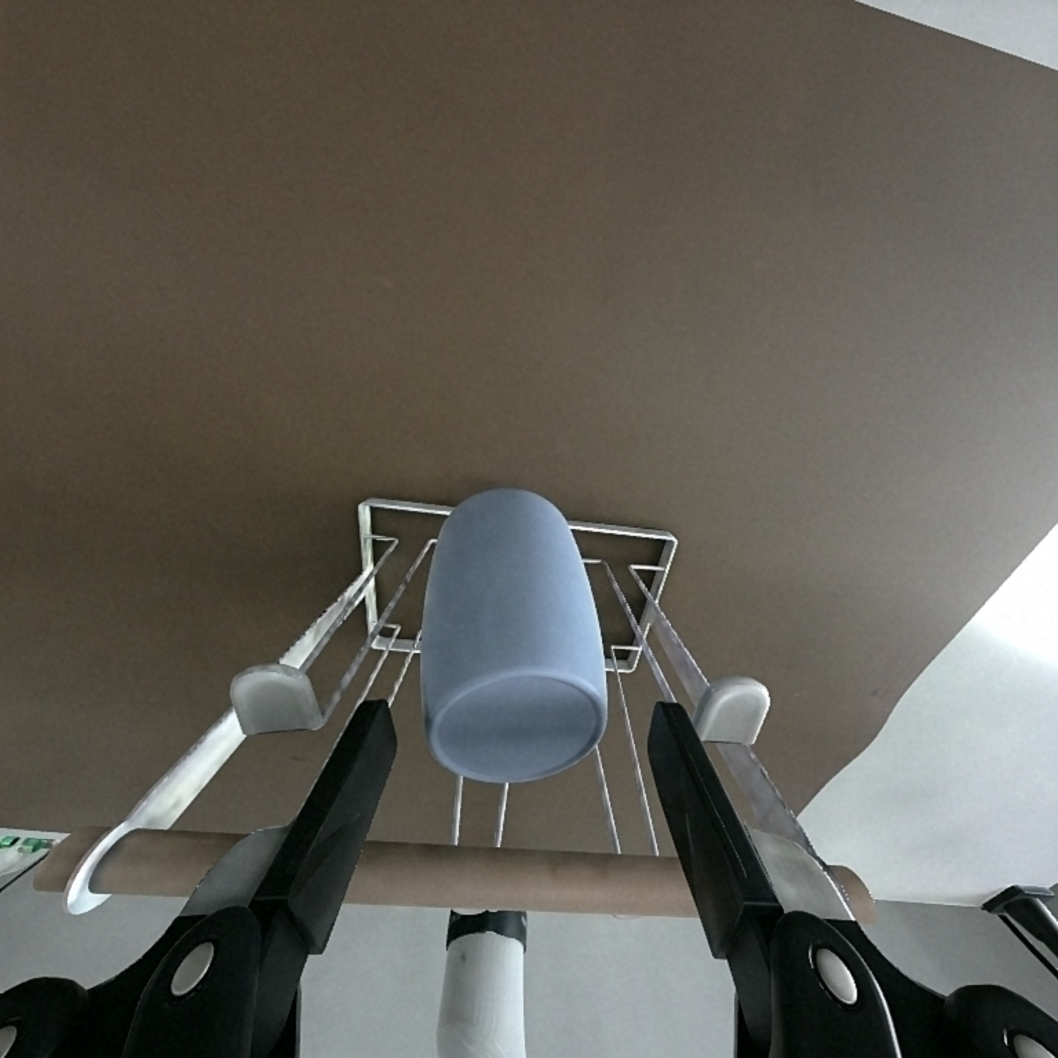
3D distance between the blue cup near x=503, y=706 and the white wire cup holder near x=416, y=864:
2.4 inches
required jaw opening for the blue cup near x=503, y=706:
2.3 inches
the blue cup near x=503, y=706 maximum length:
4.5 inches
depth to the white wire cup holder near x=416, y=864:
3.7 inches
